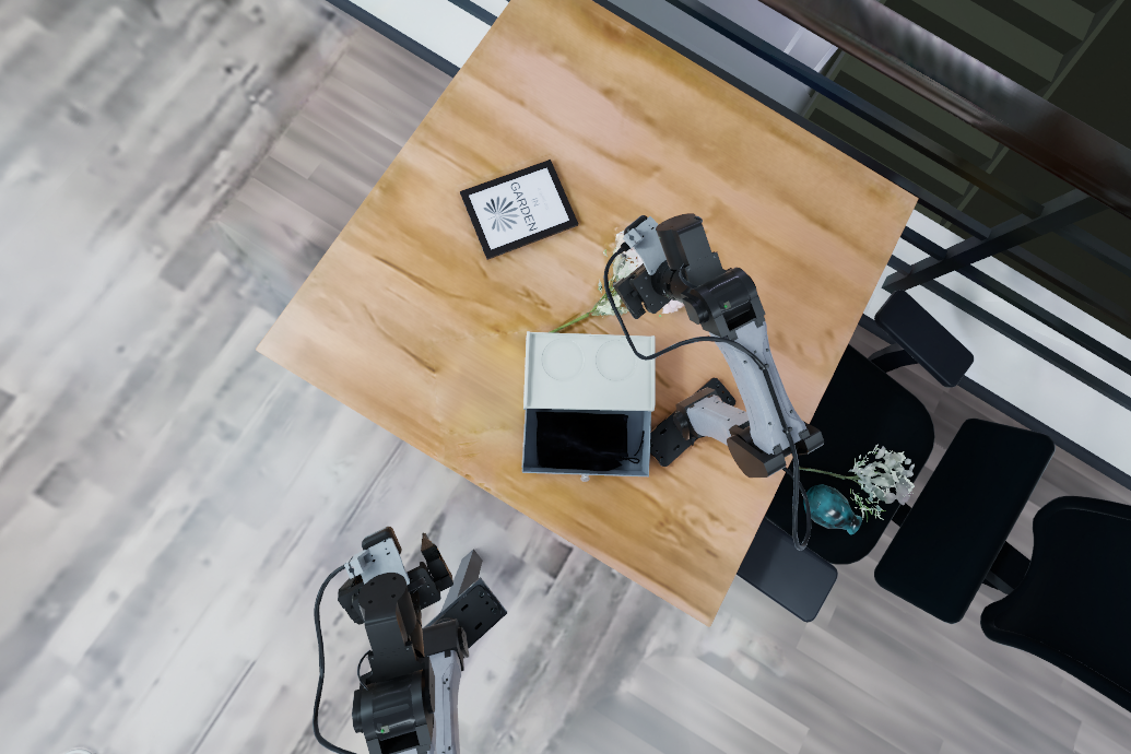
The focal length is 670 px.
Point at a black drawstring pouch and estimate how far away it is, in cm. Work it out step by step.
Position in the image: (596, 451)
Opposite edges: (536, 441), (626, 441)
Apparent size = 626 − 536 = 90 px
Actual size ≈ 17.0 cm
Depth = focal length × actual size ÷ apparent size = 670 × 17.0 ÷ 90 = 126.6 cm
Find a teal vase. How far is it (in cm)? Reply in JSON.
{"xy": [834, 515], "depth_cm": 156.3}
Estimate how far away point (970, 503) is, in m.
1.57
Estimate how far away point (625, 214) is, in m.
1.42
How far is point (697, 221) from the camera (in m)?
0.87
